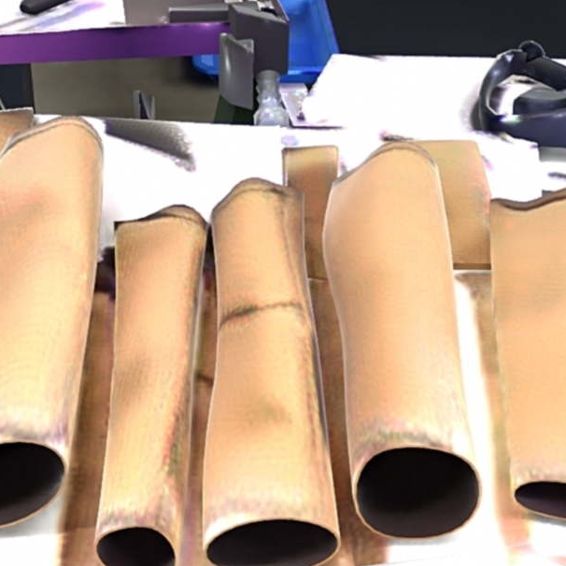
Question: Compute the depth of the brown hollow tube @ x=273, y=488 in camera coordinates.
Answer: ~65.1 cm

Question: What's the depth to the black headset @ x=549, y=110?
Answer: ~100.3 cm

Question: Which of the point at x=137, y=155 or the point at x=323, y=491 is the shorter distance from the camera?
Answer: the point at x=323, y=491

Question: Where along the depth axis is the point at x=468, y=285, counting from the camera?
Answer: ~87.9 cm

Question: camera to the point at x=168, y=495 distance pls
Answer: ~65.9 cm

